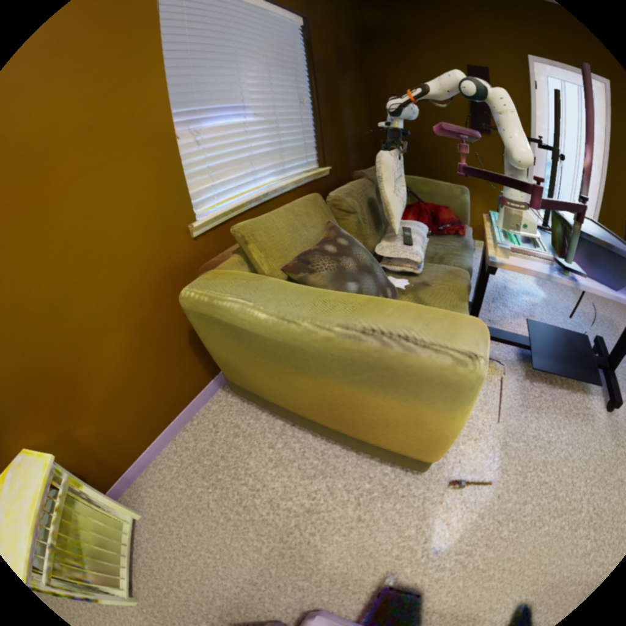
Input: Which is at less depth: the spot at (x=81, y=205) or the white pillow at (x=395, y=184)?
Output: the spot at (x=81, y=205)
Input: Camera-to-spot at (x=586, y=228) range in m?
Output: 0.63 meters
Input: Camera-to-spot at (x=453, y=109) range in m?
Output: 1.88 meters
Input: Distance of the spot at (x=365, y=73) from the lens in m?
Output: 1.98 meters
